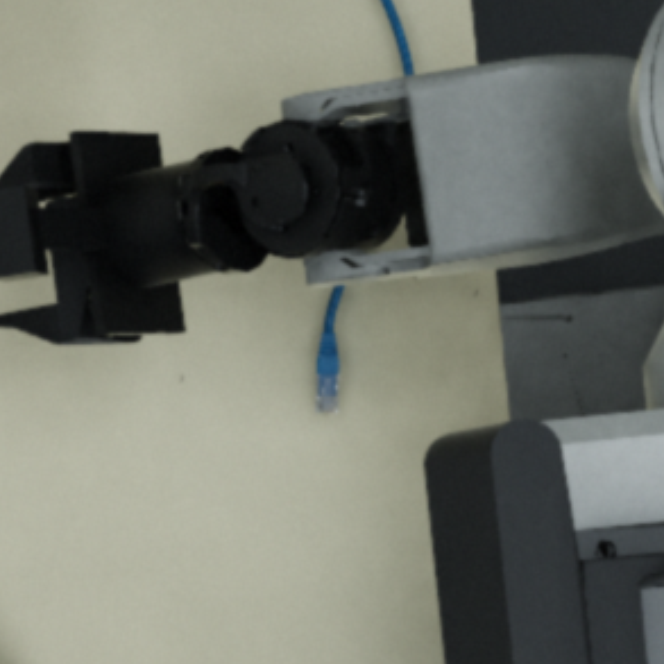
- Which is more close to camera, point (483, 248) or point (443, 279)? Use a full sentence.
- Between point (483, 248) and point (443, 279), the one more in the foreground is point (483, 248).
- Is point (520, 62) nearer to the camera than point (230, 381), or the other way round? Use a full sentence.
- From the camera's viewpoint, the closer of point (230, 381) and point (520, 62) is point (520, 62).
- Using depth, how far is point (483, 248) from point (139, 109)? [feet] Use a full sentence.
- Taking depth into account, point (483, 248) and point (139, 109) are 1.2 ft apart.
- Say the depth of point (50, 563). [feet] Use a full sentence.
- Measured from the camera, point (50, 563) is 7.2 ft away.
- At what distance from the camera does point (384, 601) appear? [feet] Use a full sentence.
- In this image, the depth of point (384, 601) is roughly 7.2 ft.
